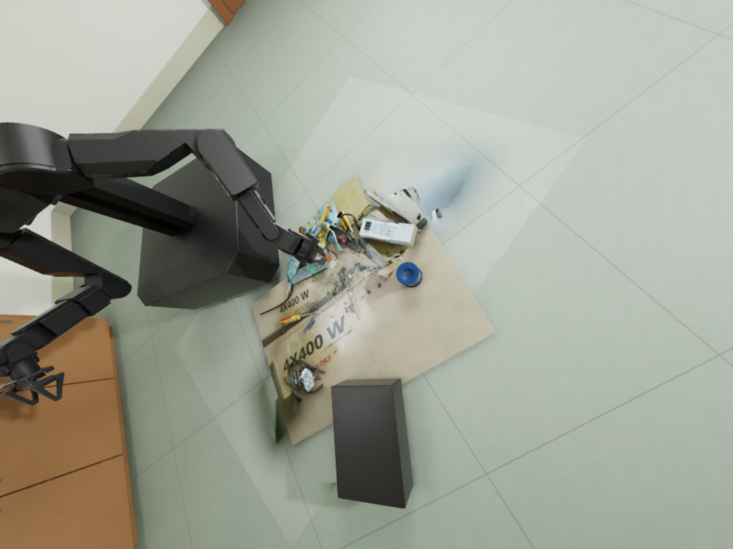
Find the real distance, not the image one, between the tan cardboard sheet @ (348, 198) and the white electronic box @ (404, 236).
approx. 325 mm

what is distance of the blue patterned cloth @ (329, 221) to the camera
approx. 1031 mm

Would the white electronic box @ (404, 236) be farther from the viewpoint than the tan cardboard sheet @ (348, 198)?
no

